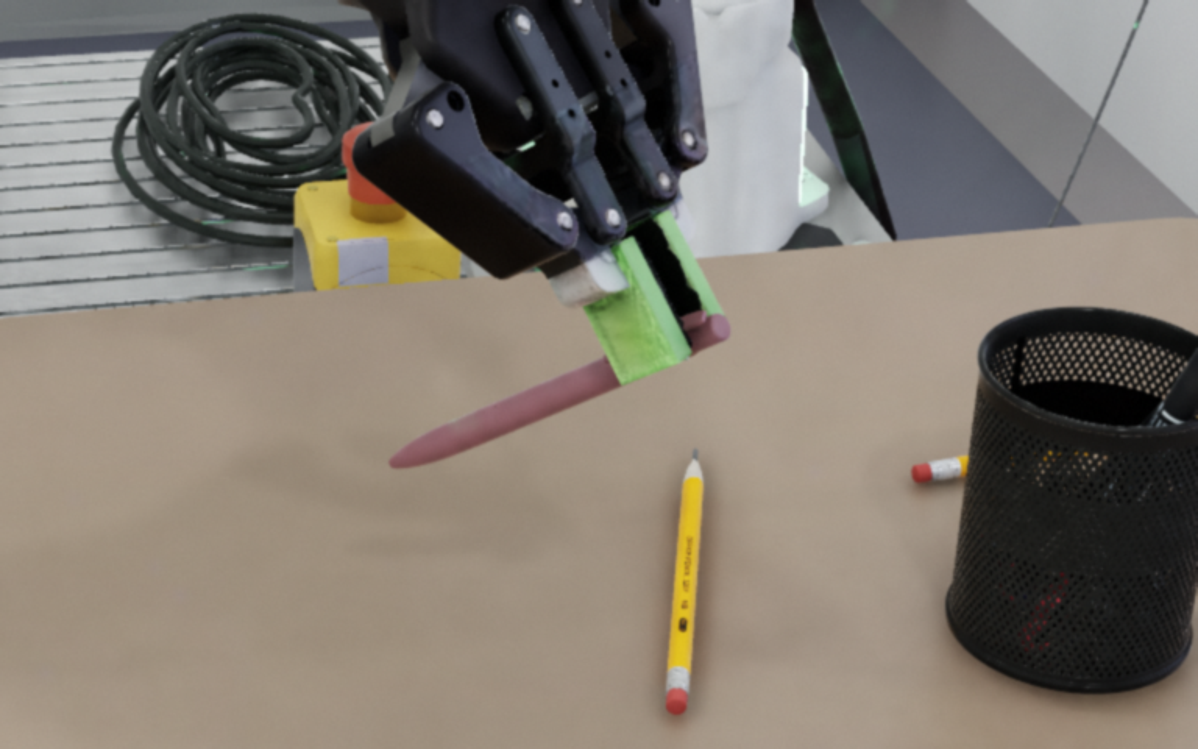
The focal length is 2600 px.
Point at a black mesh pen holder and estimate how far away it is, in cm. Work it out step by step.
Location: (1097, 646)
Opposite edges: (1062, 691), (1097, 307)
Size in pixels = √((1097 − 1062)² + (691 − 307)²) = 386 px
Real size ≈ 12.9 cm
Depth = focal length × real size / size in pixels = 2600 × 12.9 / 386 = 86.9 cm
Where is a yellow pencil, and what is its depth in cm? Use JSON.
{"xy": [928, 473], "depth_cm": 95.6}
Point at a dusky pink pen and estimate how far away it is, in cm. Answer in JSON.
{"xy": [518, 417], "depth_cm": 76.6}
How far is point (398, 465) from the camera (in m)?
0.806
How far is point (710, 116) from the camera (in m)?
1.323
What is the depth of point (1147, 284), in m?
1.112
